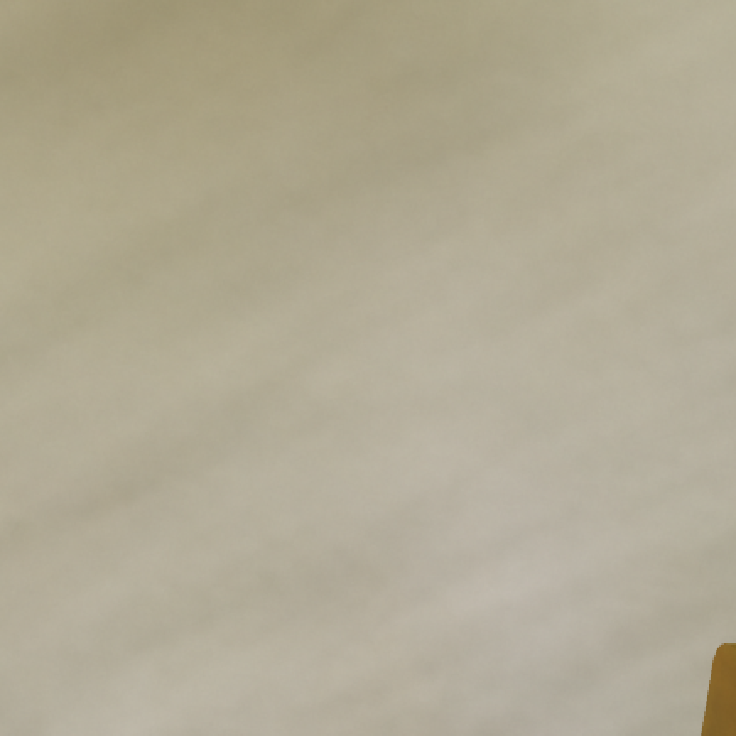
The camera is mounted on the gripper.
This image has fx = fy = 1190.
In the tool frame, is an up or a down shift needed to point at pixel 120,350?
You'd move down.
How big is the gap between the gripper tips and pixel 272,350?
Around 0.114 m to pixel 272,350.
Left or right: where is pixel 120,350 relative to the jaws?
Left, I think.
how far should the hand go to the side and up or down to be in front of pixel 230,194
It needs 0.013 m left and 0.001 m up.
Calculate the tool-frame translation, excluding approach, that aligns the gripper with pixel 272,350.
It's 0.007 m left and 0.029 m down in the gripper's frame.
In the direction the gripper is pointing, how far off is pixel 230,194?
Looks like 0.107 m.
